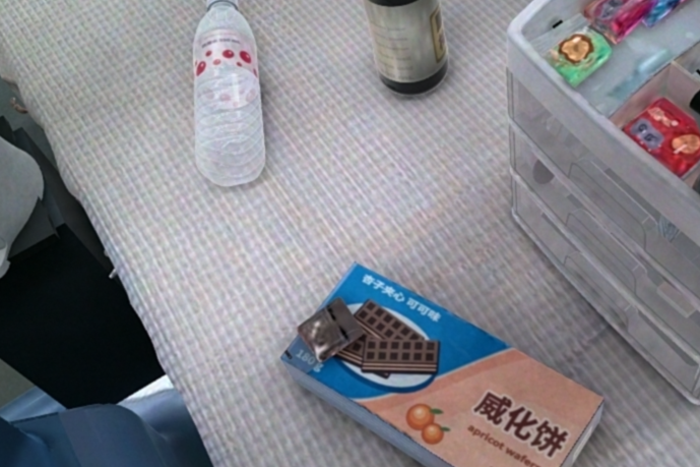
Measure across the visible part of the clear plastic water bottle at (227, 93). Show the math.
Real size ≈ 5.9 cm
Edges: (194, 94), (259, 93)
Size in the image = sqrt((259 - 194)^2 + (94 - 93)^2) = 65 px
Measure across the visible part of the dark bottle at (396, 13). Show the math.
Real size ≈ 6.4 cm
Edges: (366, 20), (440, 5)
Size in the image = sqrt((440 - 366)^2 + (20 - 5)^2) = 76 px
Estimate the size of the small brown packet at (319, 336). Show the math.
Real size ≈ 6.1 cm
Edges: (284, 362), (352, 314)
Size in the image = sqrt((352 - 284)^2 + (362 - 314)^2) = 83 px
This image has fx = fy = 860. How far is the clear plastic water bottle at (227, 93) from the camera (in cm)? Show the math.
Distance from the camera = focal length * real size / size in the image = 860 * 5.9 / 65 = 78.1 cm
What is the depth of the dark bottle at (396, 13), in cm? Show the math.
Distance from the camera = focal length * real size / size in the image = 860 * 6.4 / 76 = 72.4 cm
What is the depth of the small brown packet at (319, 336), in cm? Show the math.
Distance from the camera = focal length * real size / size in the image = 860 * 6.1 / 83 = 63.2 cm
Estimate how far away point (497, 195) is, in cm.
73.2
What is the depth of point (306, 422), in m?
0.653
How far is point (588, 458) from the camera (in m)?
0.605
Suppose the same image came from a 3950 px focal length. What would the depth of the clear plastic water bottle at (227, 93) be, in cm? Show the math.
Distance from the camera = focal length * real size / size in the image = 3950 * 5.9 / 65 = 358.5 cm
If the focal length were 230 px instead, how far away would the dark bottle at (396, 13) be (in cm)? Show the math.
Distance from the camera = focal length * real size / size in the image = 230 * 6.4 / 76 = 19.4 cm
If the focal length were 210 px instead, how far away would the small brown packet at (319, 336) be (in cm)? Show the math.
Distance from the camera = focal length * real size / size in the image = 210 * 6.1 / 83 = 15.4 cm
